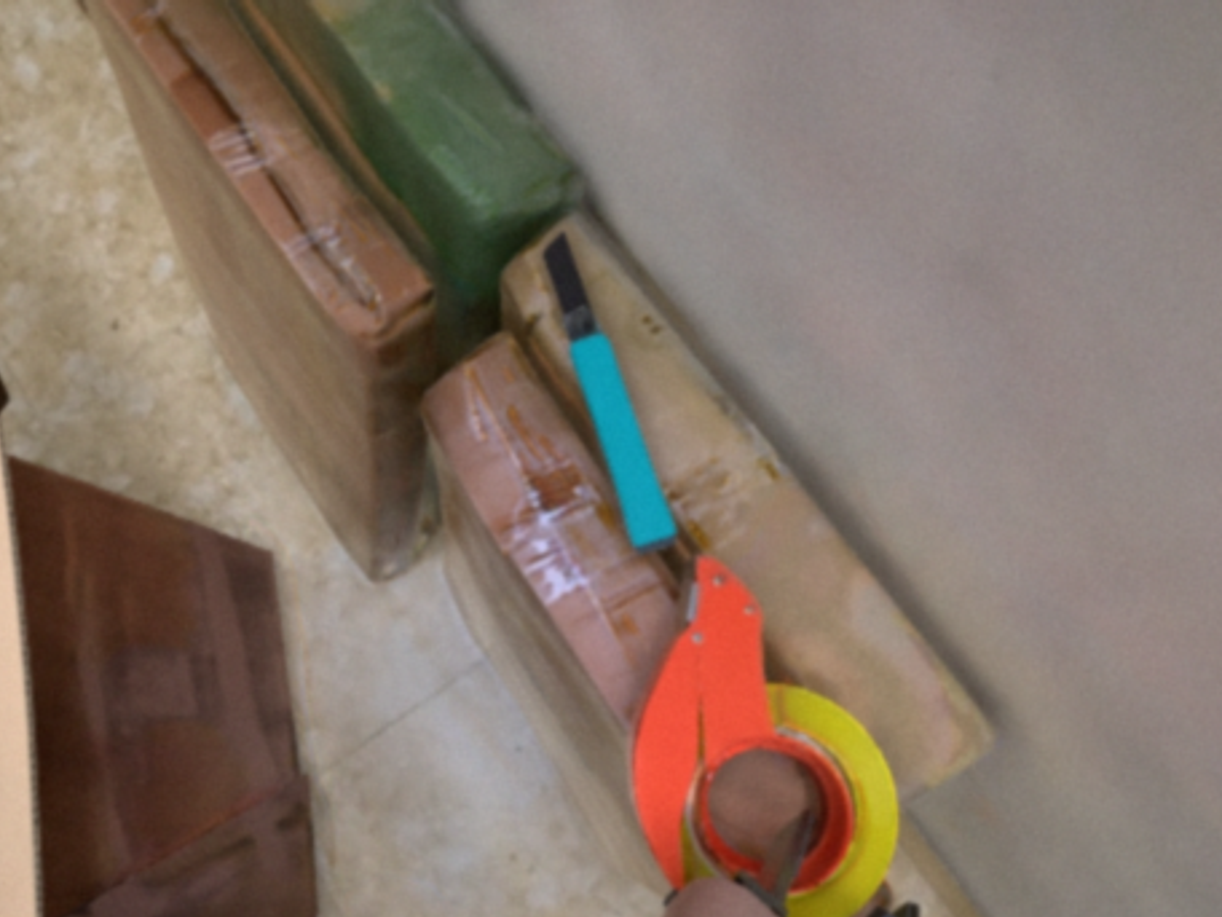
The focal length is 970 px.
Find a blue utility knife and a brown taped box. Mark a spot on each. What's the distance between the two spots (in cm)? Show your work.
Blue utility knife: pixel (617, 414), depth ≈ 58.4 cm
Brown taped box: pixel (285, 229), depth ≈ 63.7 cm
Gap across the image ≈ 24.9 cm
Depth gap = 63.7 - 58.4 = 5.3 cm
Straight-line distance = √(gap across the image² + depth gap²) = √(24.9² + 5.3²) = 25.5 cm
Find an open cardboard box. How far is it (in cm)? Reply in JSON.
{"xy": [167, 752], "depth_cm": 83.1}
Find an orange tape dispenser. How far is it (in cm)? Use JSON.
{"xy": [692, 714], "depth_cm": 50.5}
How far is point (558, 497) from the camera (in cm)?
58.8
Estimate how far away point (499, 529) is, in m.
0.586
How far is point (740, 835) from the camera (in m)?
0.551
